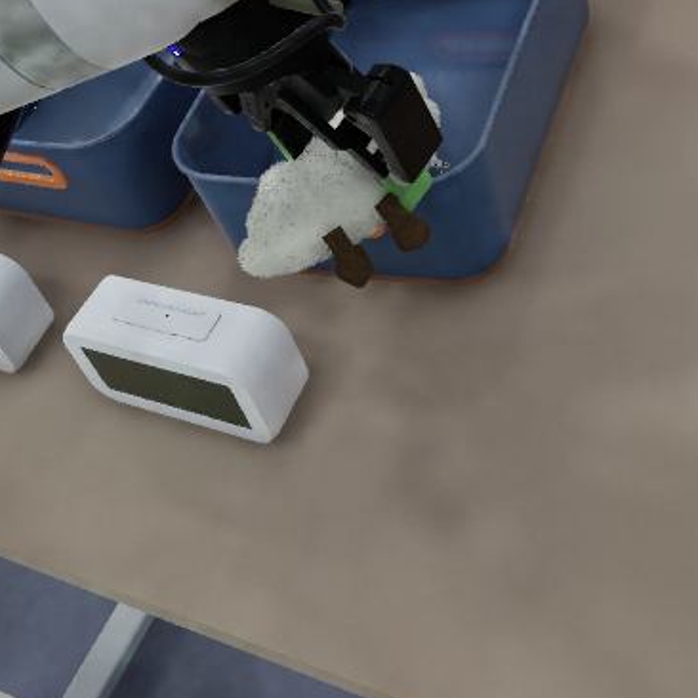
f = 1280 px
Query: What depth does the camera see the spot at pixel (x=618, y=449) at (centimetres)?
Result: 66.6
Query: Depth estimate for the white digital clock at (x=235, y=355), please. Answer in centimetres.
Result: 68.7
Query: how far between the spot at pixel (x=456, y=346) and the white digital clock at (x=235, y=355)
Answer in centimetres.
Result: 13.2
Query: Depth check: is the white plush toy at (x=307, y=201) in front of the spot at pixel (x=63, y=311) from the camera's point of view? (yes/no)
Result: yes
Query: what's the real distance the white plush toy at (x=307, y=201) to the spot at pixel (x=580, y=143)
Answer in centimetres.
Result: 24.8
